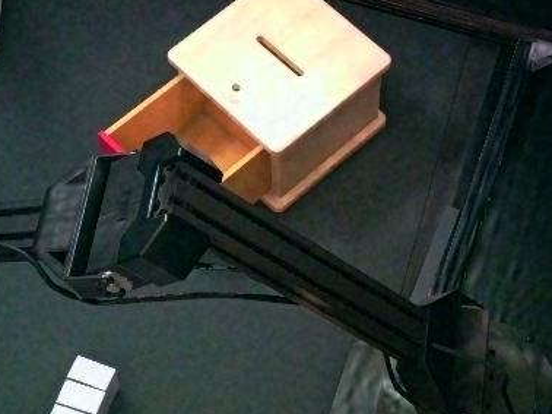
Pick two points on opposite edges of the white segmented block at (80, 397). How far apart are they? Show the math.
True span ≈ 4.6 cm
Opposite edges: (59, 390), (109, 407)
Span in the image = sqrt((109 - 59)^2 + (407 - 390)^2) = 53 px
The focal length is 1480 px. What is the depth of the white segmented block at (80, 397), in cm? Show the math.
Distance from the camera = focal length * true span / span in the image = 1480 * 4.6 / 53 = 128.5 cm
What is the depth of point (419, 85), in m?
1.48
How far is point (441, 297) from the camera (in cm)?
114.2
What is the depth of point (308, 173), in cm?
140.6
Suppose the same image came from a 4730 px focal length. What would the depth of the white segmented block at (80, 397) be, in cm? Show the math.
Distance from the camera = focal length * true span / span in the image = 4730 * 4.6 / 53 = 410.5 cm
